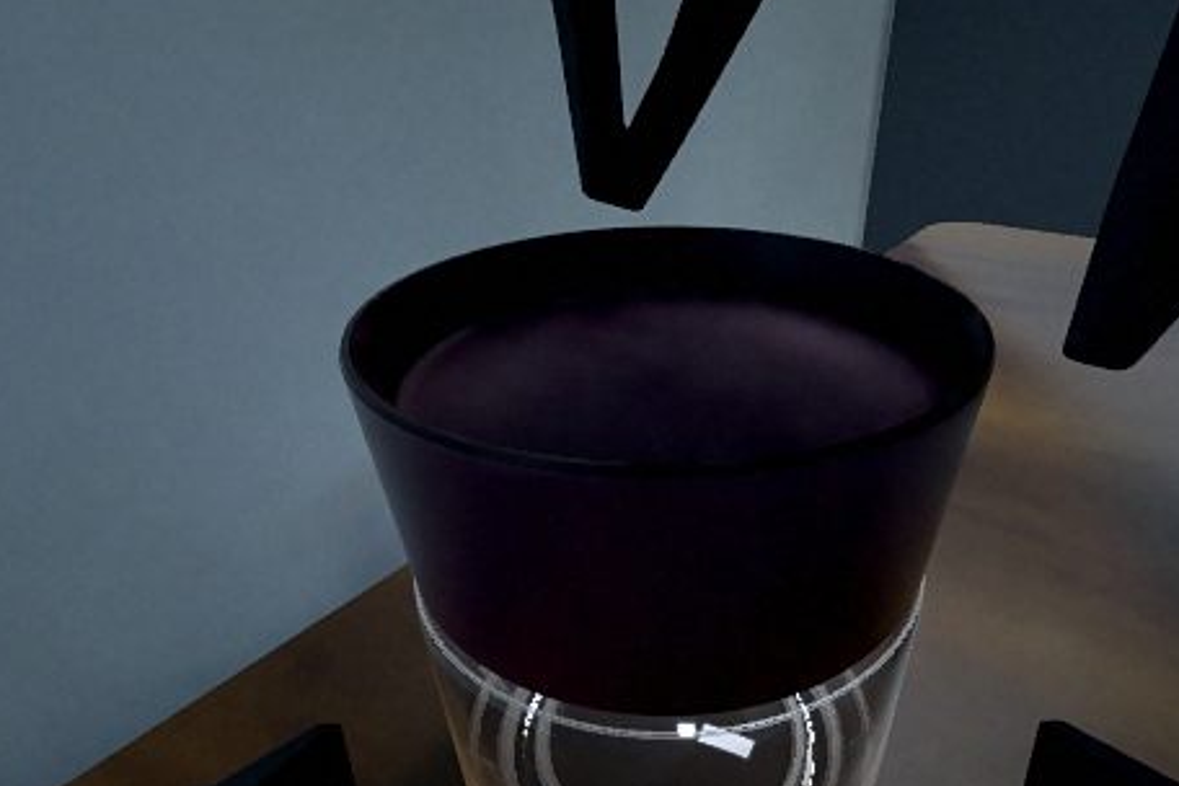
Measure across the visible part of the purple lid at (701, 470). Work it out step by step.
Real size ~ 7.0 cm
Edges: (375, 470), (959, 470)
Apparent size = 959 - 375 = 584 px
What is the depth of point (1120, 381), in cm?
31.7
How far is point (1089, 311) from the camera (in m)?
0.07
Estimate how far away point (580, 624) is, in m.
0.08
